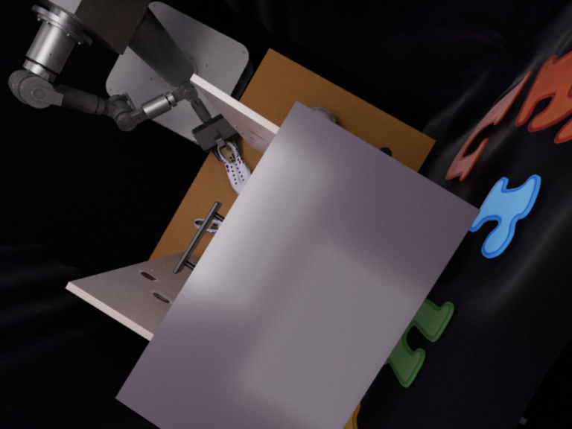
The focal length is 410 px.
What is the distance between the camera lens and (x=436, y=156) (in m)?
1.776

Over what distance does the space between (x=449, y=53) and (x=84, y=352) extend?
1.996 m

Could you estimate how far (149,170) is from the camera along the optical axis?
8.143ft

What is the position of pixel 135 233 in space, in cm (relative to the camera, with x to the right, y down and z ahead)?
(-90.4, 11.4, 248.5)

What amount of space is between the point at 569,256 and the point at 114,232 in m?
2.419

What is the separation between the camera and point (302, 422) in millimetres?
619

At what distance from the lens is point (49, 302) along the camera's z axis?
199.9 cm

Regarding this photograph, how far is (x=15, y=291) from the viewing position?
74.46 inches

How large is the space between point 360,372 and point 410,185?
28.7cm

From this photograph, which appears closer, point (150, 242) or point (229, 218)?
point (229, 218)

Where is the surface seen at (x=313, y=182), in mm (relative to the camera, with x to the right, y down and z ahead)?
(41, -47, 619)

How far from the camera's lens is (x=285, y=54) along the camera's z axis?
2437 mm

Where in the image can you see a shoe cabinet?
(304, 348)

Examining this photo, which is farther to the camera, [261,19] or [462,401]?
[261,19]

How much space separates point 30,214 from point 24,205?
0.064 m

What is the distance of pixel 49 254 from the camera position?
2.489m

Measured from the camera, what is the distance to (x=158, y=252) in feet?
5.651

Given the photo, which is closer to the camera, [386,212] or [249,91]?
[386,212]
